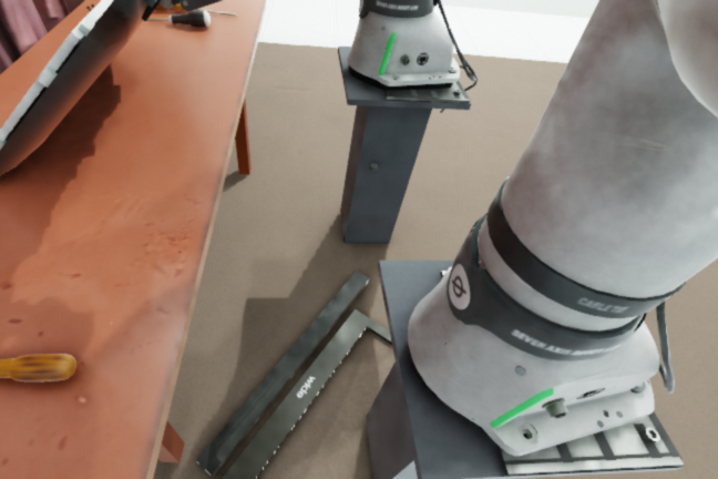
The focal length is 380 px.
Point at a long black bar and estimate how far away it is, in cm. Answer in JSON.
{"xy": [224, 449], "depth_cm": 72.6}
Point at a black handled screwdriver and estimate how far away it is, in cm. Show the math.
Position in the image: (197, 18)
Opposite edges: (156, 18), (210, 18)
Apparent span = 210 - 156 = 54 px
Actual span: about 12.6 cm
Distance = focal length * actual span / apparent span = 380 * 12.6 / 54 = 88.7 cm
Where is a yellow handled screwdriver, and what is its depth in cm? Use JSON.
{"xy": [52, 370], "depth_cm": 33.5}
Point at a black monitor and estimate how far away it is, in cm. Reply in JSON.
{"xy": [120, 24], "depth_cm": 36.9}
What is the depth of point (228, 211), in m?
1.163
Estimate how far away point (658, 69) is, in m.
0.186
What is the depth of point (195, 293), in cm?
43.2
